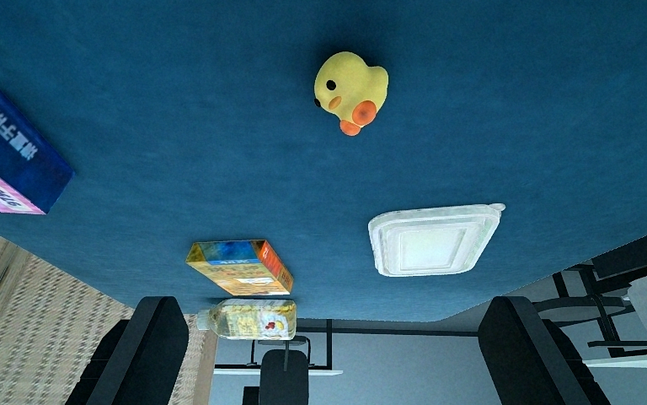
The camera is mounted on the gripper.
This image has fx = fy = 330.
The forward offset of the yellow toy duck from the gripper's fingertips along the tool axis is 9.3 centimetres.
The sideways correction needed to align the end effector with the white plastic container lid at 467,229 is 13.7 centimetres right.
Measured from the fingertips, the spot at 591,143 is 22.6 centimetres away.
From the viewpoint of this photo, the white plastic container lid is 32.2 centimetres away.
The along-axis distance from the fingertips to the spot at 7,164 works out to 11.0 centimetres.
